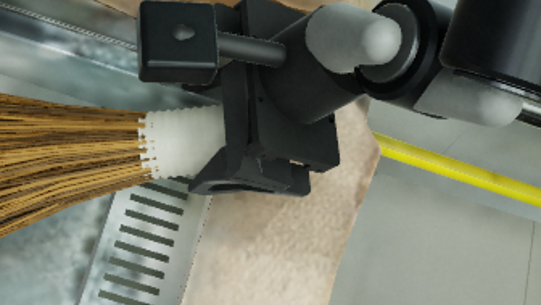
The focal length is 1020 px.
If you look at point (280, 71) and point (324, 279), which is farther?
point (324, 279)

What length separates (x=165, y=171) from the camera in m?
0.661

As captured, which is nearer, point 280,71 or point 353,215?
point 280,71

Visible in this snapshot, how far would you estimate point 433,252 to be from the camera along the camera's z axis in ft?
5.235

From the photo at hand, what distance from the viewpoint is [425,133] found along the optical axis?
148.7 centimetres

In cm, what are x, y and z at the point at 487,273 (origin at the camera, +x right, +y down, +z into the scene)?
(34.0, 19.0, 160.3)

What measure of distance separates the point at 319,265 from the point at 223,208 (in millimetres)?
74

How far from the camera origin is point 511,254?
64.05 inches

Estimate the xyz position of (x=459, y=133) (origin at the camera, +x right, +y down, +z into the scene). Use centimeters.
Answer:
(27.2, -2.8, 146.7)

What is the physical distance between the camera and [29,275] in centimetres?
68.7

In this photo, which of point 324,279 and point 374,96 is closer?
point 374,96

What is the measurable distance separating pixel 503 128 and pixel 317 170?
0.869 meters

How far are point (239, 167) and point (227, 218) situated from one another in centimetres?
9.6

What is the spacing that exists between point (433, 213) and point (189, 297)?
40.36 inches

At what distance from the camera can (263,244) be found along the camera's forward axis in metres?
0.672

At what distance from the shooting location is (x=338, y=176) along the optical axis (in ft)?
2.310

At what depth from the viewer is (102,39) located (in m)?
0.708
